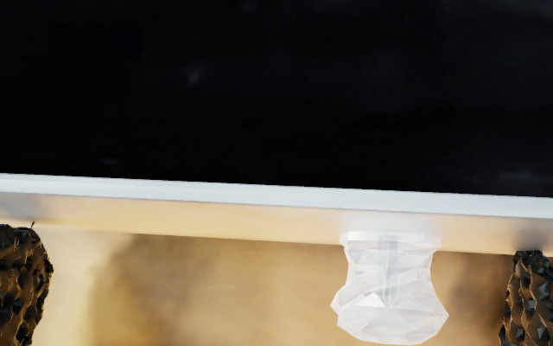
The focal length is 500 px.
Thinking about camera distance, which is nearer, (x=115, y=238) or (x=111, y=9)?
(x=111, y=9)

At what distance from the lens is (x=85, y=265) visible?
0.11 meters

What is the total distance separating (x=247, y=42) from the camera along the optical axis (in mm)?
83

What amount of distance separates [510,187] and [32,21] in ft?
0.28

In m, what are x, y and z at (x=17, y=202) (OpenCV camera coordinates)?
(-0.034, 0.004, 0.065)

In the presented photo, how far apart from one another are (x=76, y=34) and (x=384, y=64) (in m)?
0.05

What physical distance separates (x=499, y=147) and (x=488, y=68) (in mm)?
12

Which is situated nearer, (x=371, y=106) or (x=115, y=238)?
(x=371, y=106)

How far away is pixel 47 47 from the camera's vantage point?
0.09 meters

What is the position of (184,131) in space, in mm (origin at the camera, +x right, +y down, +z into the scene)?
(-15, -7, 84)

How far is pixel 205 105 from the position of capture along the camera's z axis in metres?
0.08

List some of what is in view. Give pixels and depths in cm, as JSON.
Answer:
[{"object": "drawer box", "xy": [400, 269], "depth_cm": 7.3}]

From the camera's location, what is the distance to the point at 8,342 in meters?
0.09

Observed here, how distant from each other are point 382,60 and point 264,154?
0.94 inches

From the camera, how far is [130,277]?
112 mm

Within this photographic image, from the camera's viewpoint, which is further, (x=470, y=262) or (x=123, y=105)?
(x=470, y=262)

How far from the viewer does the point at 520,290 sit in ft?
0.30

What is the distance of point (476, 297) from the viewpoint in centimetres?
10.4
